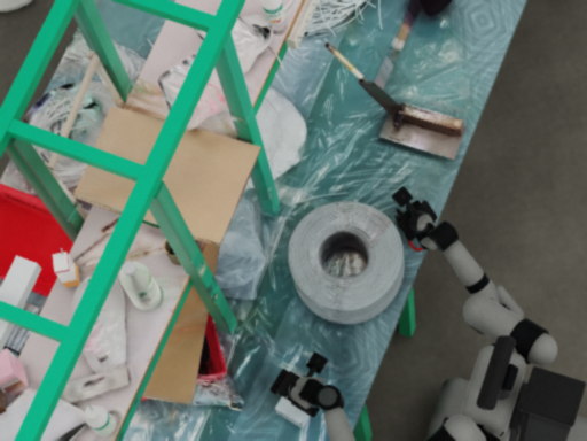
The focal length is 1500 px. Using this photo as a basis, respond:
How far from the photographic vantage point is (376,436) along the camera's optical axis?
4.734 meters

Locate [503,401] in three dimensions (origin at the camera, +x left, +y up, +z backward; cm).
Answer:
(-50.0, -42.9, -357.3)

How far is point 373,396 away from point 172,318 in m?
1.308

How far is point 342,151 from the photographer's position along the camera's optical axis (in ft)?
14.047

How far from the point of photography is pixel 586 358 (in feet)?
15.611

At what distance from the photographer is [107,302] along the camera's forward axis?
11.686 ft

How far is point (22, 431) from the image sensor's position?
2924 mm

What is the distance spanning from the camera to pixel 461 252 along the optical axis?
12.871 ft

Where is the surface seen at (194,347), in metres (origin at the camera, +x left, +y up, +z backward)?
(0.265, -0.338, -4.015)

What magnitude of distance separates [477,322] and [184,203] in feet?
2.542

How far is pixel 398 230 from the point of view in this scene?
13.721ft

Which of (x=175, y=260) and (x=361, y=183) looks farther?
(x=361, y=183)

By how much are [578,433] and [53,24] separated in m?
2.127

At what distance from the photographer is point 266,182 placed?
398.5cm

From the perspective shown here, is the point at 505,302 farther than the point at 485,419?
Yes

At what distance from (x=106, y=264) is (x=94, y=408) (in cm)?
50.3

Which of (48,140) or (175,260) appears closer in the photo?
(48,140)
